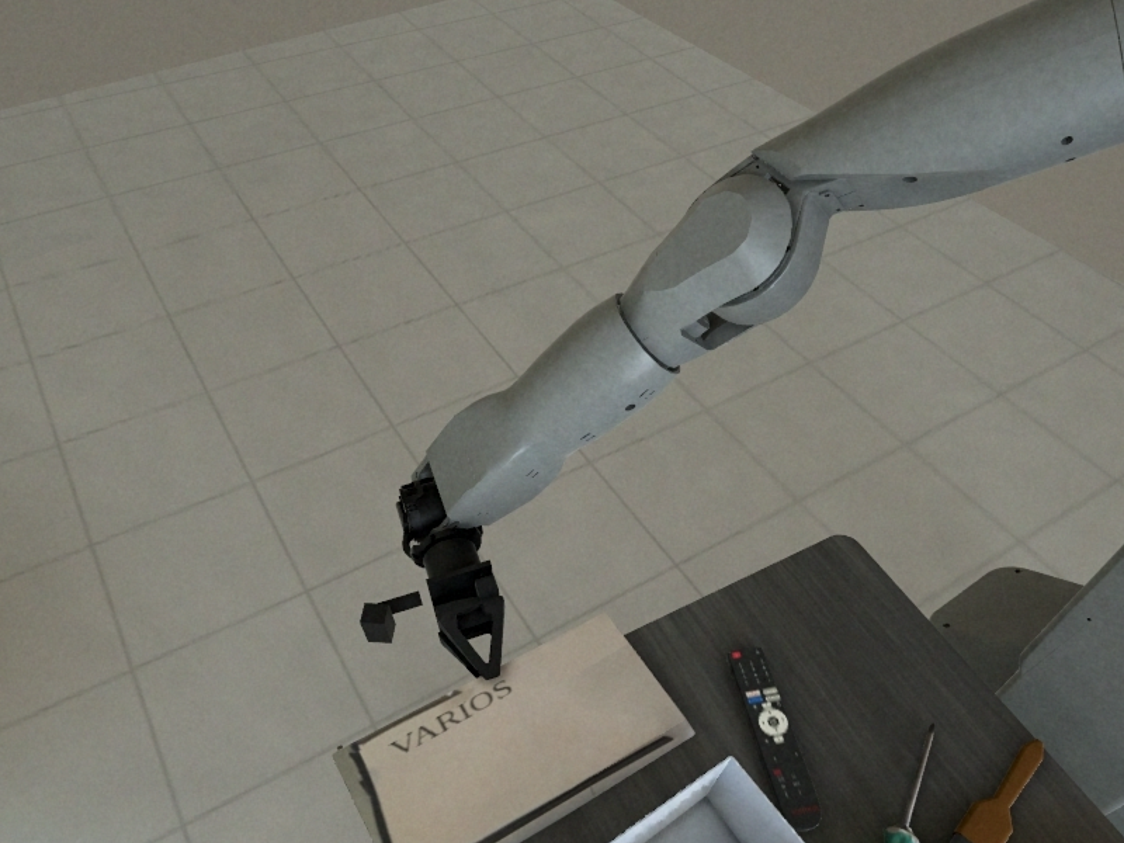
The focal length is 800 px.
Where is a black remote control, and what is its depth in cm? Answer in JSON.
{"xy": [805, 817], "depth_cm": 69.7}
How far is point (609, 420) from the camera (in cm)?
76.4
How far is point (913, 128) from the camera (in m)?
0.584
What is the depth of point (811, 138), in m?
0.634
